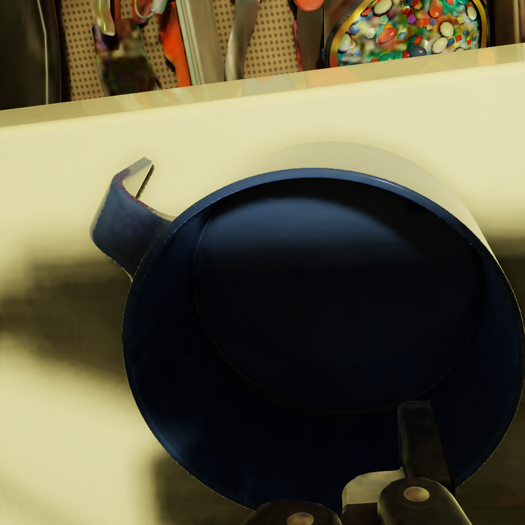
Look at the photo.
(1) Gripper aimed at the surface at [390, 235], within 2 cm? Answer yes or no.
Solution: no
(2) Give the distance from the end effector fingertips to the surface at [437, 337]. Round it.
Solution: ~9 cm
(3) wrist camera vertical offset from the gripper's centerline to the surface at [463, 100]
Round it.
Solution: 7 cm up
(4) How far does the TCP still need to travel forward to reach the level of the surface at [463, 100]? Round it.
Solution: ~8 cm
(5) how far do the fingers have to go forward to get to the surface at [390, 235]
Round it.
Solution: ~8 cm
